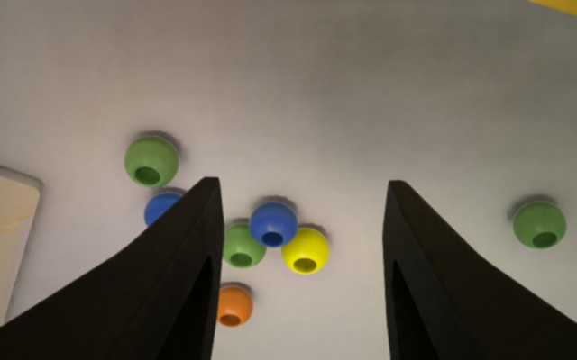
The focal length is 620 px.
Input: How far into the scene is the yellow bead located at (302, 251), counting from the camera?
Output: It's about 24.0cm away.
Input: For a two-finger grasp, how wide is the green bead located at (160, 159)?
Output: It's about 1.9cm across.
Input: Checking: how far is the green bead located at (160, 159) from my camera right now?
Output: It's about 21.1cm away.
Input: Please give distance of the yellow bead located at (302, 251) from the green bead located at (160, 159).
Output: About 6.7cm, straight-line.
